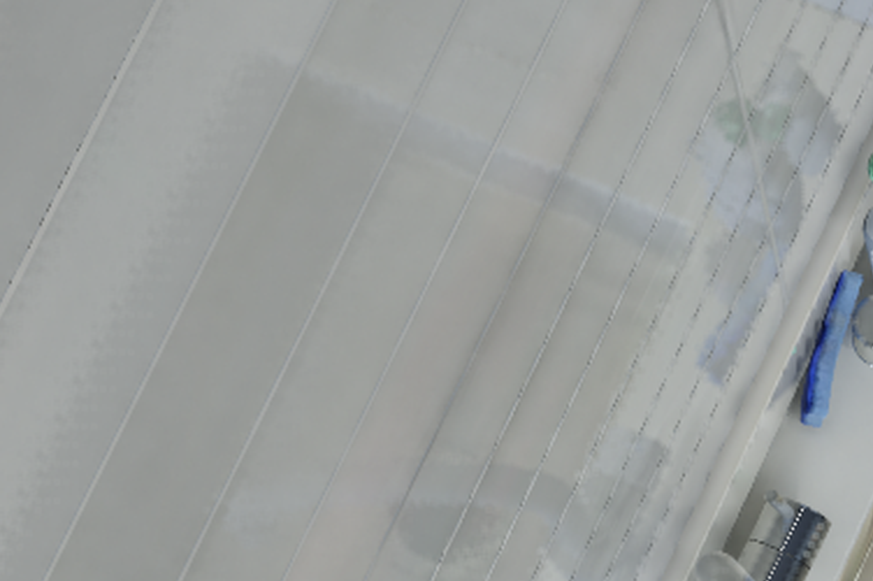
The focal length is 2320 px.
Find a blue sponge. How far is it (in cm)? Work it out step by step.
Position in the image: (816, 382)
Opposite edges: (808, 425), (848, 272)
Apparent span = sqrt((848 - 808)**2 + (425 - 272)**2) = 158 px
Real span ~ 12.0 cm
Distance = focal length * real span / apparent span = 2320 * 12.0 / 158 = 176.2 cm
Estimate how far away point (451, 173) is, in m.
0.868
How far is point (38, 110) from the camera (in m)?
0.559
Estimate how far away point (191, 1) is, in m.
0.611
